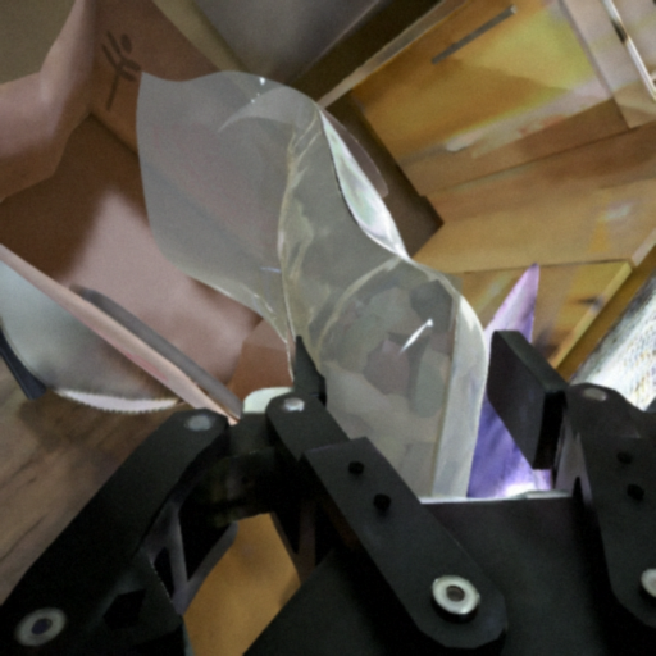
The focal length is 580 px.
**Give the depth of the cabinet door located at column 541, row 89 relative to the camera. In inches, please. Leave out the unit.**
38

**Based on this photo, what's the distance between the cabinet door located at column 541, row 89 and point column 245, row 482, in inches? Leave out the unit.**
40

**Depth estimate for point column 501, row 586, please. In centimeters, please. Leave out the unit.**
8

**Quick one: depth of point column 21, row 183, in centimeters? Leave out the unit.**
49

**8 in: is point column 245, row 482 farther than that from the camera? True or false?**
false

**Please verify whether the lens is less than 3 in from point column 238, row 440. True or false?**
false

